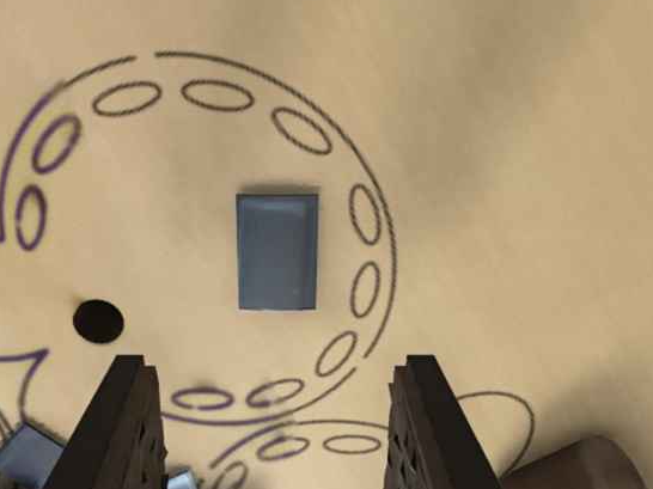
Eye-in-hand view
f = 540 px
Measured from the fingertips, the flat blue rectangular tile at <276, 282> is 29 millimeters away.
The point at <42, 283> lies roughly 56 millimeters from the fingertips.
